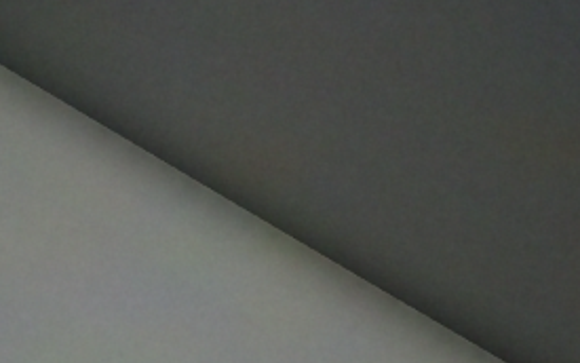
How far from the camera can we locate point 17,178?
104 mm

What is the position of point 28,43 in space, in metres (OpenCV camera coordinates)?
(-0.075, -0.040, 0.126)

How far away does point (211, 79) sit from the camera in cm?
11.0

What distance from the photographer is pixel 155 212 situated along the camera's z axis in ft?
0.37

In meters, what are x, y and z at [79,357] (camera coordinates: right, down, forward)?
(-0.039, 0.032, 0.080)

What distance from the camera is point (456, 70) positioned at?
0.09 meters

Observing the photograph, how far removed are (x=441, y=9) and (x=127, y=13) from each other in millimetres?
65

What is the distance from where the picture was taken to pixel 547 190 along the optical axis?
0.320ft

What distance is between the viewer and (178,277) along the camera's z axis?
101 mm

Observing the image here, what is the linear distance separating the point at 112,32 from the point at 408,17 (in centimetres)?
6.6

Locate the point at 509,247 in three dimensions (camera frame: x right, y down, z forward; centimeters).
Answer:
(3.8, 1.3, 10.5)

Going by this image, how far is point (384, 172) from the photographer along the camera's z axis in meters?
0.11

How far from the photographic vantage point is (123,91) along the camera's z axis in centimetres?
12.1

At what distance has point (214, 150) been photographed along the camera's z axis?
0.12 metres
